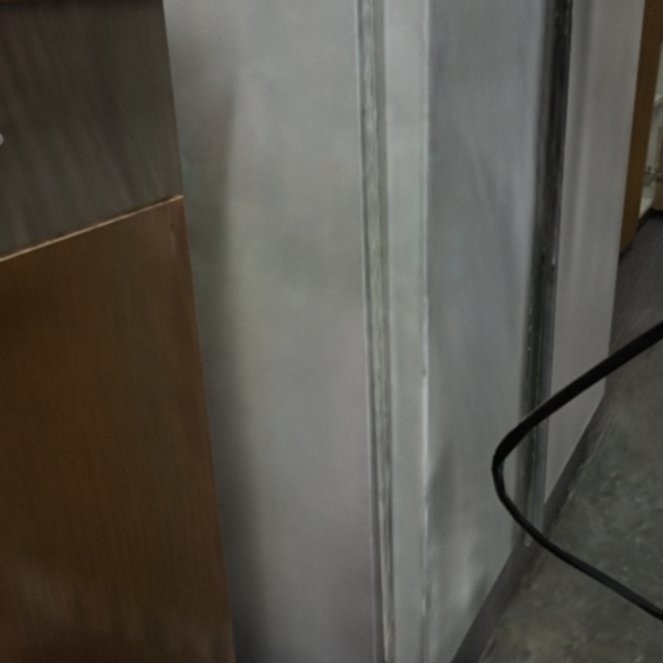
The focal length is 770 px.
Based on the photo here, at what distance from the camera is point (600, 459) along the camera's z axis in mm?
1442

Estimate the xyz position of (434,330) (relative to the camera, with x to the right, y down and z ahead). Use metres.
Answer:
(0.089, -0.001, 0.666)

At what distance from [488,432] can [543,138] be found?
0.329m

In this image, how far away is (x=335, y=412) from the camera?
73.9cm

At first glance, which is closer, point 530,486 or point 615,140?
point 530,486

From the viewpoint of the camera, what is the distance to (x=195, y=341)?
682 millimetres

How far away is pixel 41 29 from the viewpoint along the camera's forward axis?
492 millimetres

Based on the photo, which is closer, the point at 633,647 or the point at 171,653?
the point at 171,653

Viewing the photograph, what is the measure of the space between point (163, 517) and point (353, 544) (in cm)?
20.6

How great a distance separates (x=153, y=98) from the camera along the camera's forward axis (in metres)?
0.583

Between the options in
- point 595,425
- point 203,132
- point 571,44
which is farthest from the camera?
point 595,425

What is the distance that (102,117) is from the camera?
1.794 ft

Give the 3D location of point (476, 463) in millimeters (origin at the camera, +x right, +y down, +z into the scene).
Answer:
(159, 144, 841)

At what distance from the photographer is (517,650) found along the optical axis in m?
1.050

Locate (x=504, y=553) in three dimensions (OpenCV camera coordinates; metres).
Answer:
(0.230, 0.294, 1.020)

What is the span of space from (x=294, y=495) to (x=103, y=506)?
9.44 inches

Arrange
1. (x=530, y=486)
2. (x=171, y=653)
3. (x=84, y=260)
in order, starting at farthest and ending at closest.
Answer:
(x=530, y=486), (x=171, y=653), (x=84, y=260)

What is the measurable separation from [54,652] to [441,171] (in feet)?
1.601

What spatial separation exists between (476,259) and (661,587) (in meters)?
0.709

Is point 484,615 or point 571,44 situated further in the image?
point 484,615

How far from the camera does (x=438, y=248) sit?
2.104 ft

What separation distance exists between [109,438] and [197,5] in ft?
1.200

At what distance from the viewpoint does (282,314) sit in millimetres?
727
